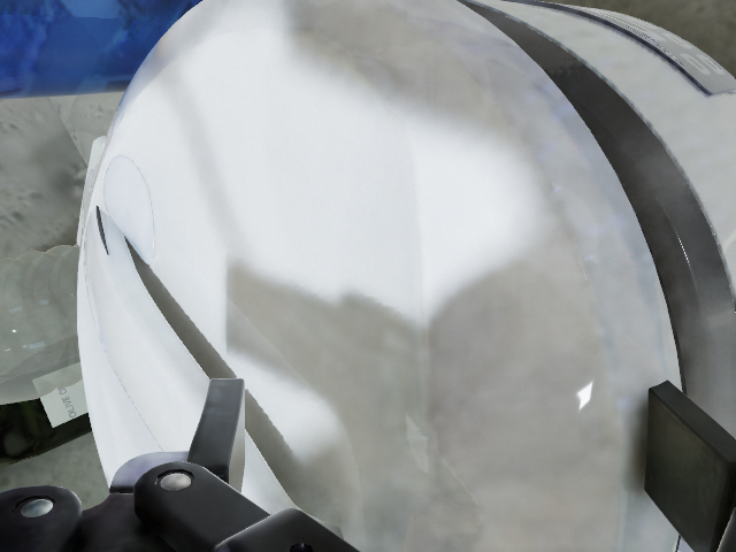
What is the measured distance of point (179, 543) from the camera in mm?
99

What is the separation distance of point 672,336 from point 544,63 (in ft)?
0.31

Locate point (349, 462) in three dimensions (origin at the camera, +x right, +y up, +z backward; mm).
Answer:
(-5, -48, -187)

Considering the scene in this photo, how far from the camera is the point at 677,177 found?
20.7 cm

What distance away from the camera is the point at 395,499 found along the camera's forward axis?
172 mm

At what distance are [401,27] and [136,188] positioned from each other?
12.5 cm

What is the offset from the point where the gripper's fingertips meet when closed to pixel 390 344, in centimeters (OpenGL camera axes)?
(-1.0, 1.1, -0.1)

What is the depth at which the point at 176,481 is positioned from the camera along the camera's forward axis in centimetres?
10.8

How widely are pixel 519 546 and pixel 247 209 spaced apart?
118 millimetres

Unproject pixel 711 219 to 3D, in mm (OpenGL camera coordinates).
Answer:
(99, 16, -208)

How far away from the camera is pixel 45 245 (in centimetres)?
64.7

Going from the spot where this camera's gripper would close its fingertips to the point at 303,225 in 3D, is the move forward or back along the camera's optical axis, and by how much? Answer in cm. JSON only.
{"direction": "forward", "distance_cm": 2.5}

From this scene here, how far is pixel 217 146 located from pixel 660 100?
141 millimetres

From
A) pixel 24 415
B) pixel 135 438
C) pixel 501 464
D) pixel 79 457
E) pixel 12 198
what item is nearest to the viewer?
pixel 501 464

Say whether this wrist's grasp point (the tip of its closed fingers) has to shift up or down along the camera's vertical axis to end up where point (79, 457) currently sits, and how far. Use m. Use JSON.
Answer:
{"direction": "down", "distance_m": 0.117}

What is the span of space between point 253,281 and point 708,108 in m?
0.18

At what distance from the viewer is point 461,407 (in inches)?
6.21

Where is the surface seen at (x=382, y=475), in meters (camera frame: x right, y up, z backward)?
(0.004, -0.049, -0.176)

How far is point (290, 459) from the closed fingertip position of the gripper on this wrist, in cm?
5.8

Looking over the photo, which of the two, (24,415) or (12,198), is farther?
(12,198)

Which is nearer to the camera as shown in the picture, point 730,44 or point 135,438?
point 135,438

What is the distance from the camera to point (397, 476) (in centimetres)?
17.3

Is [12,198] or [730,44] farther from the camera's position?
[12,198]

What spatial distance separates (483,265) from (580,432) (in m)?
0.04

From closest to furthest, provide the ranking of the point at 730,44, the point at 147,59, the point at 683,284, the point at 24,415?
the point at 683,284
the point at 147,59
the point at 730,44
the point at 24,415

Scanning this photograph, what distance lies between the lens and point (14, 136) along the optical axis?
67.9cm

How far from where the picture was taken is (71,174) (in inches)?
27.60
